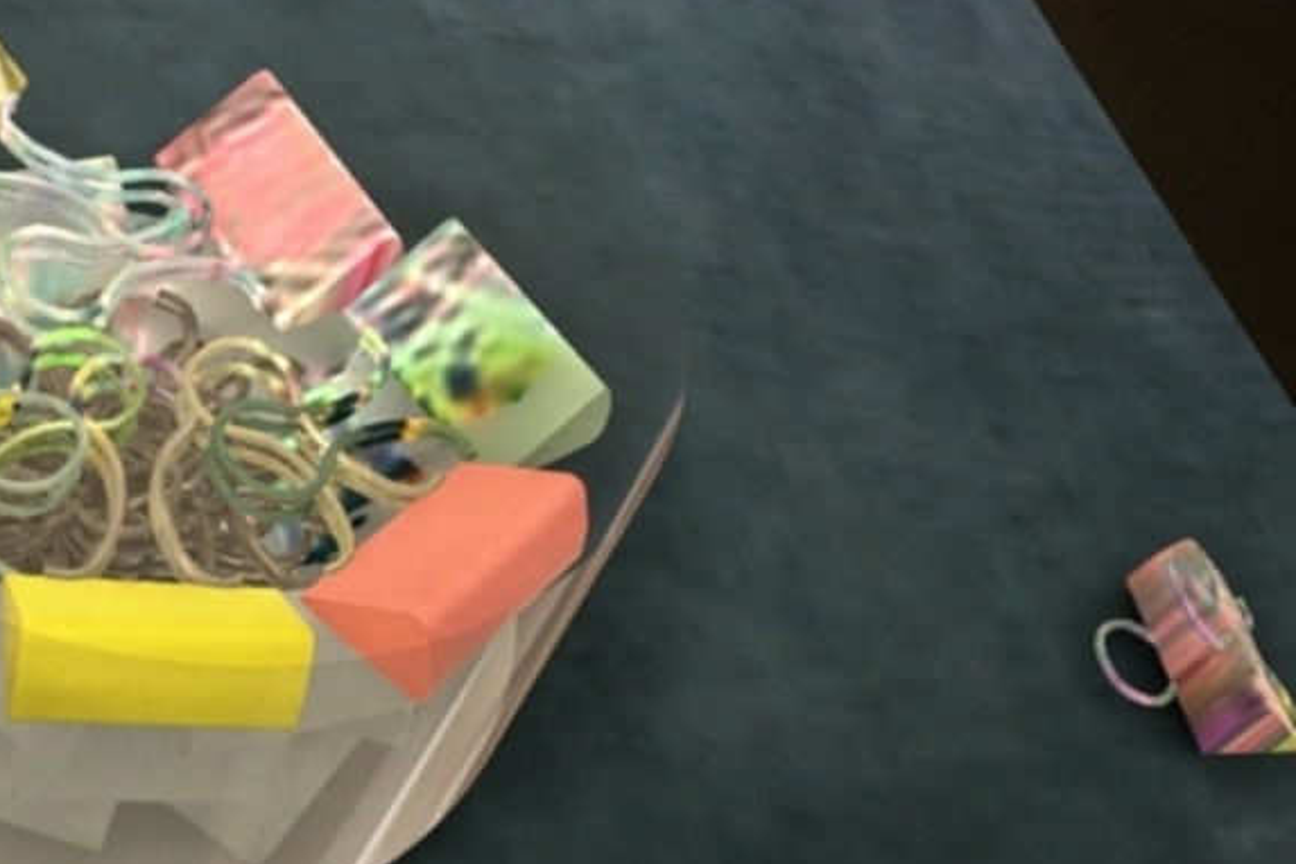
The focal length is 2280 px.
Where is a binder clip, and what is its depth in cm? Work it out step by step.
Position in the image: (1208, 618)
Endpoints: (1126, 580), (1268, 752)
Apparent size = √((1268 - 1126)² + (752 - 580)²) = 223 px
Physical size ≈ 2.7 cm
Distance = focal length · physical size / apparent size = 2280 · 2.7 / 223 = 27.6 cm
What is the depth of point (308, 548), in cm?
24.0
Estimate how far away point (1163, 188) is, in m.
0.088
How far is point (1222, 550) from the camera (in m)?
0.302
